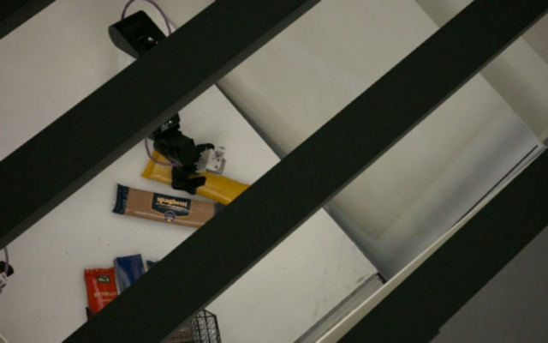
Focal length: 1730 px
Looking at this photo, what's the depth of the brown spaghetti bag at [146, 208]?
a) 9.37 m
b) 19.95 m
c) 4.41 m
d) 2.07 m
c
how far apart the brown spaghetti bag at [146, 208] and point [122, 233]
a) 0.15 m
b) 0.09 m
b
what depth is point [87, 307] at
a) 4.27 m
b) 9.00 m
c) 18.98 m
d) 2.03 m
a
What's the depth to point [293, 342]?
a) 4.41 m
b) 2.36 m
a
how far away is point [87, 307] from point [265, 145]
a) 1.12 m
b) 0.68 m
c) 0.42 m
b
